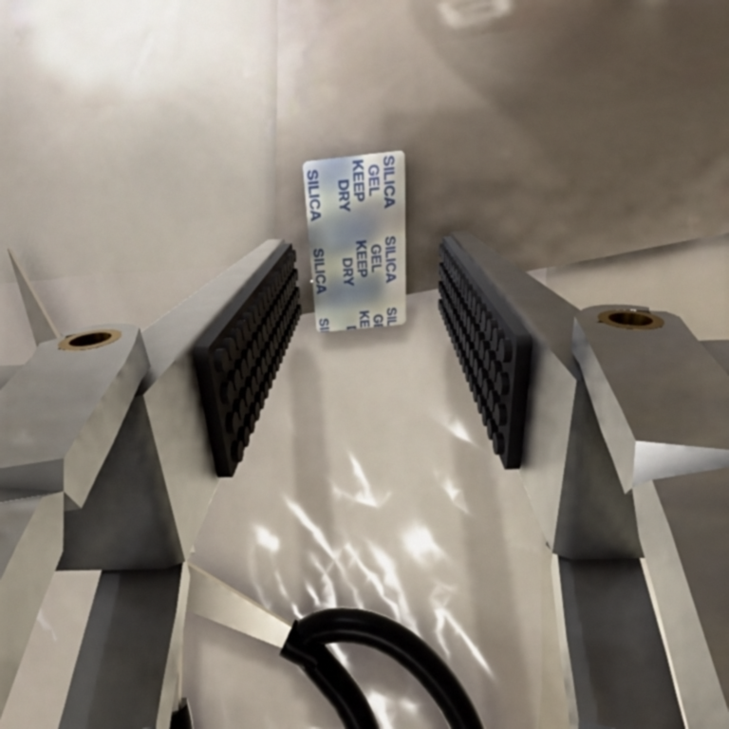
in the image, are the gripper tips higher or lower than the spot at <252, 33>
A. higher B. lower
B.
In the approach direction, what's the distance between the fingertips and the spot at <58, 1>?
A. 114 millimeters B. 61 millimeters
B.
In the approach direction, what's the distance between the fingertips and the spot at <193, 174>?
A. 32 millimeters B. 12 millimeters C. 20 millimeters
A.
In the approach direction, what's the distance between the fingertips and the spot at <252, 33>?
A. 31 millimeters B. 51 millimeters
B.
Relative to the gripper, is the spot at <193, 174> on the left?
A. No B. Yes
B.
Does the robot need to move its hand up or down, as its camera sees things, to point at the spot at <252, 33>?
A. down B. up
B.
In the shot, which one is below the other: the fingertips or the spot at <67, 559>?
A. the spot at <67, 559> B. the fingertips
A.
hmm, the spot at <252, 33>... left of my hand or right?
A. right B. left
B.
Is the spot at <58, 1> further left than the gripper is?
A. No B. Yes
B.
